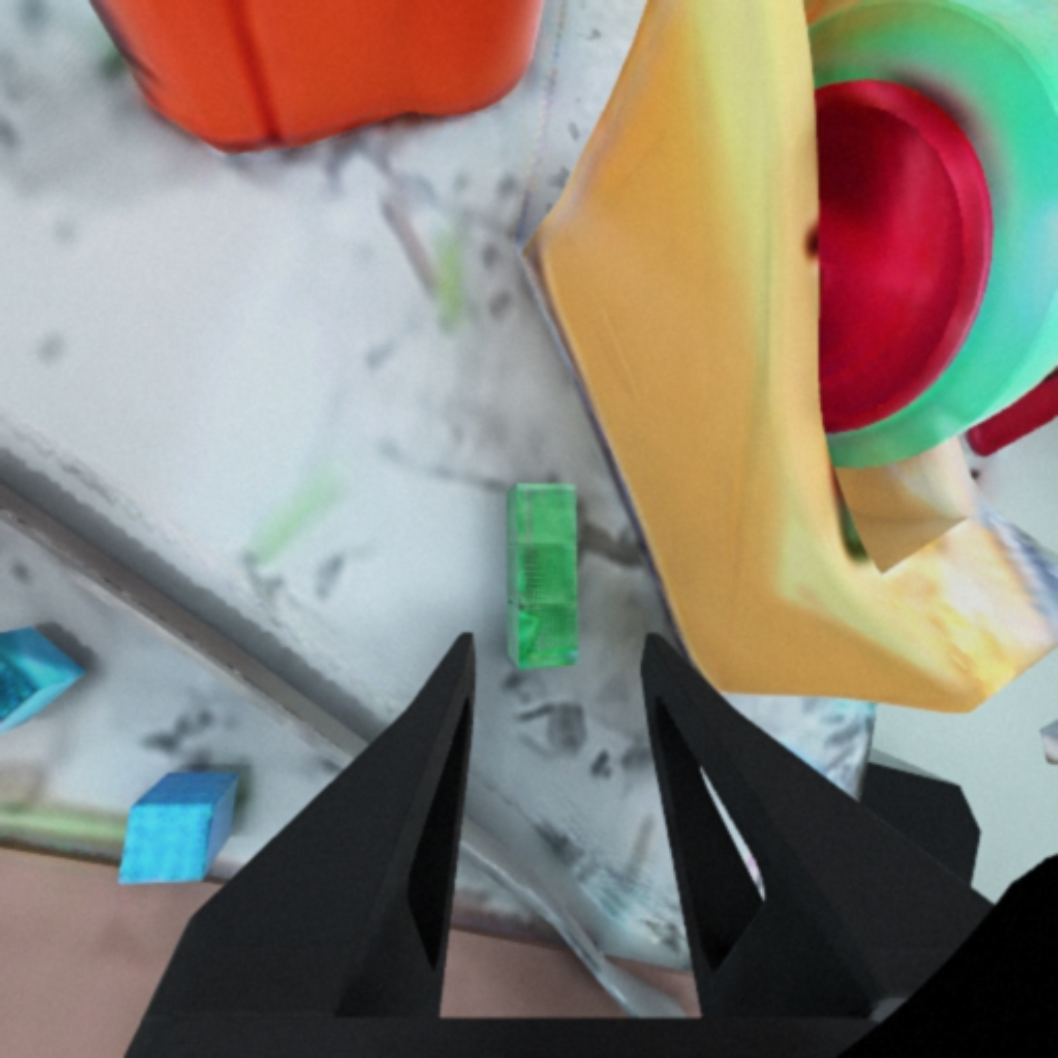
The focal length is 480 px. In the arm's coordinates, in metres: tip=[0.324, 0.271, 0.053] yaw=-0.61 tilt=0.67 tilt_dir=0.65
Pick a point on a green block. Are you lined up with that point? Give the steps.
Green block: pixel (532, 567)
Where the gripper would land if lowered straight down: (530, 629)
Gap right in the image ~ 0.001 m
Gap up in the image ~ 0.020 m
Image right, in the arm's axes = (cos(yaw), sin(yaw)) = (cos(-0.61), sin(-0.61)) = (0.820, -0.573)
Image up, in the arm's axes = (-sin(yaw), cos(yaw)) = (0.573, 0.820)
Move = gap right * image right + gap up * image up = 0.001 * (0.820, -0.573) + 0.020 * (0.573, 0.820) = (0.012, 0.016) m
Target = tip + move = (0.324, 0.271) + (0.012, 0.016) = (0.336, 0.287) m
Length of the move = sqrt(0.012**2 + 0.016**2) = 0.02000 m
Lined up (within 0.02 m)? 0.02000 >= 0.02, so no
